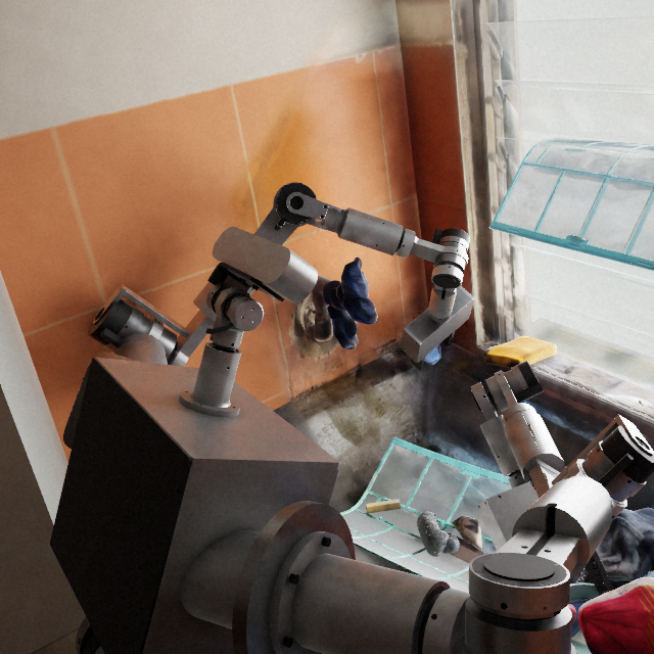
Operator: If I'm looking through this camera, how far away is the surface at (9, 606)?
Robot: Roughly 2.126 m.
Operator: Depth to the surface at (623, 514), please.
Robot: Roughly 1.172 m.
Operator: The surface at (336, 451): more than 2 m from the lens or not?
Robot: No.
Operator: Between the surface at (172, 651) and the surface at (560, 616), which is at greater depth?
Robot: The surface at (172, 651).
